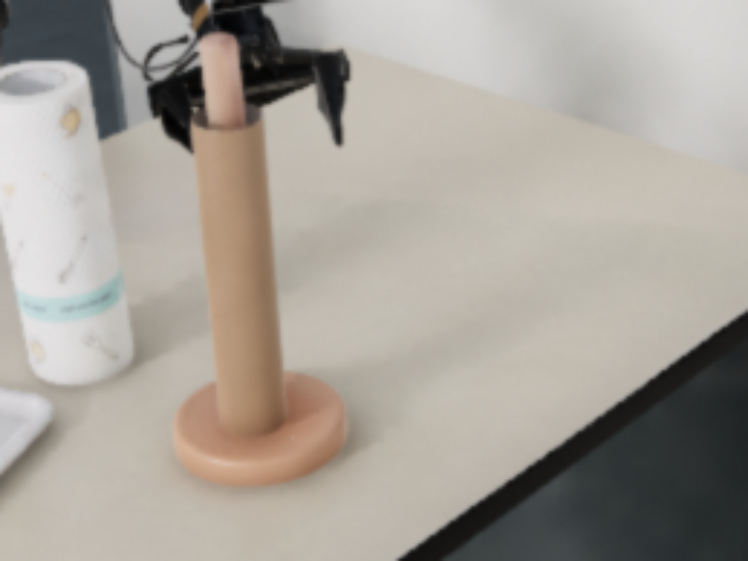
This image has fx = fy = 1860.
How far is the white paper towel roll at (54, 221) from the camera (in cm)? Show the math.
Real span ≈ 25.6 cm
Edges: (27, 61), (83, 384)
Apparent span = √((83 − 27)² + (384 − 61)²) = 328 px
Depth = focal length × real span ÷ apparent span = 1860 × 25.6 ÷ 328 = 145.2 cm
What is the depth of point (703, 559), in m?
2.038
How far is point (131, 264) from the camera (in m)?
1.638
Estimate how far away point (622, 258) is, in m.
1.644
